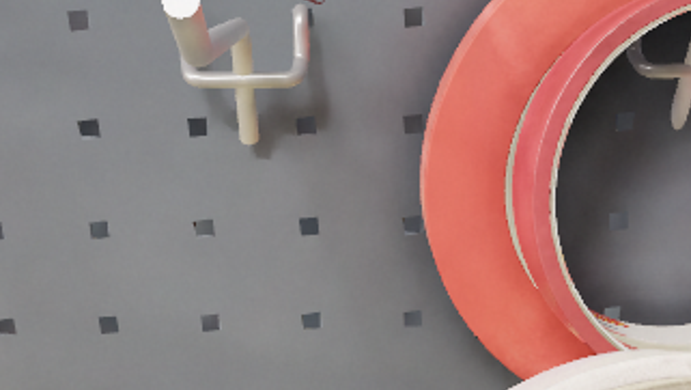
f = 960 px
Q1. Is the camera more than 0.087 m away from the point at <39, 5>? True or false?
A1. true

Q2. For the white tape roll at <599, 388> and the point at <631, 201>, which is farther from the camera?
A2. point at <631, 201>

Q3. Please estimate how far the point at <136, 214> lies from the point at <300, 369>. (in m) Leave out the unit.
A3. 0.055

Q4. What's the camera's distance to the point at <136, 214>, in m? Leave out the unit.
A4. 0.222

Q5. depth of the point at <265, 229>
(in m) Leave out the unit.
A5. 0.224

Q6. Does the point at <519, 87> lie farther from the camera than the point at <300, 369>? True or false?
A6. false

